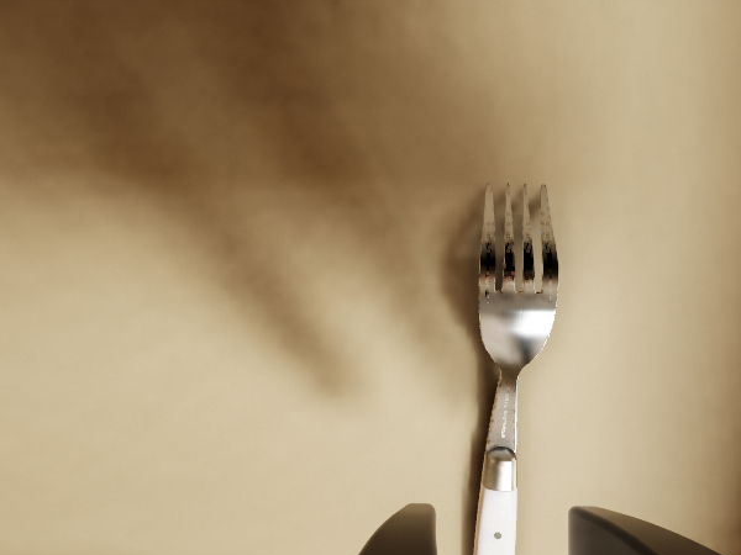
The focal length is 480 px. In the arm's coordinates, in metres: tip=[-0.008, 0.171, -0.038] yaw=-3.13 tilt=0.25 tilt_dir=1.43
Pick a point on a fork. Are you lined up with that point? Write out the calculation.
Fork: pixel (513, 321)
Going straight down, the gripper lands at: (482, 441)
Offset right in the image ≈ 0.006 m
Offset up in the image ≈ 0.053 m
Image right, in the arm's axes = (cos(yaw), sin(yaw)) = (cos(-3.13), sin(-3.13)) = (-1.000, -0.012)
Image up, in the arm's axes = (-sin(yaw), cos(yaw)) = (0.012, -1.000)
Move = offset right × image right + offset up × image up = 0.006 × (-1.000, -0.012) + 0.053 × (0.012, -1.000) = (-0.005, -0.053) m
Target = tip + move = (-0.008, 0.171) + (-0.005, -0.053) = (-0.013, 0.118) m
Length of the move = √((-0.005)² + (-0.053)²) = 0.053 m
Lined up (within 0.02 m)? 0.053 ≥ 0.02, so no
